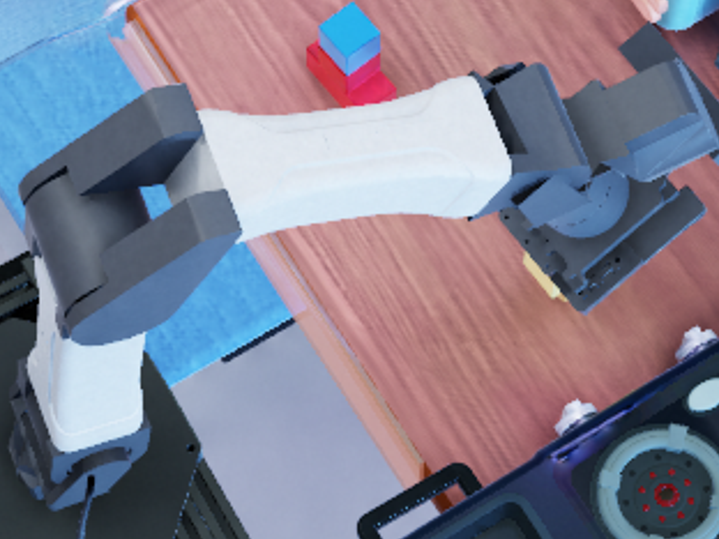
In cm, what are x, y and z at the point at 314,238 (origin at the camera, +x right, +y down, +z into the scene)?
(-3.0, -2.0, 207.5)

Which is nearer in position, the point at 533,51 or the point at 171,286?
the point at 171,286

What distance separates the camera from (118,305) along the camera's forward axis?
1651mm

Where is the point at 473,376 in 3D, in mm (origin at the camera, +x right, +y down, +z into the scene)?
(74, 69, 2042)

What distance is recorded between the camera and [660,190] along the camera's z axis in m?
1.909

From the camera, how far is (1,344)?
2.023 metres

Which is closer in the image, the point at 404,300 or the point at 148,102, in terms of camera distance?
the point at 148,102

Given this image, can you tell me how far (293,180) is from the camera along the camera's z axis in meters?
1.656

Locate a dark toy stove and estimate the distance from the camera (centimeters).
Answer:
(683, 524), 196.4 centimeters

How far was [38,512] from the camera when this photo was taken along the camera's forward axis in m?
1.983

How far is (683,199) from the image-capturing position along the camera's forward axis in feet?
6.315

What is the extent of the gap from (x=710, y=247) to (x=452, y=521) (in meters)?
0.265

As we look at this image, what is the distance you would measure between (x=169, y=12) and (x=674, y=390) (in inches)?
17.06

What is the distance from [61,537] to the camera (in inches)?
77.84

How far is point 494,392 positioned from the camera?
6.689 ft

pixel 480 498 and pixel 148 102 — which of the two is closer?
pixel 148 102

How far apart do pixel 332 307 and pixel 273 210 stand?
406mm

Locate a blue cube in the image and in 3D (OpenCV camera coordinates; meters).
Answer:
(344, 35), at (-0.010, -0.150, 2.028)

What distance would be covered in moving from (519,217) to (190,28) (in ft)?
1.037
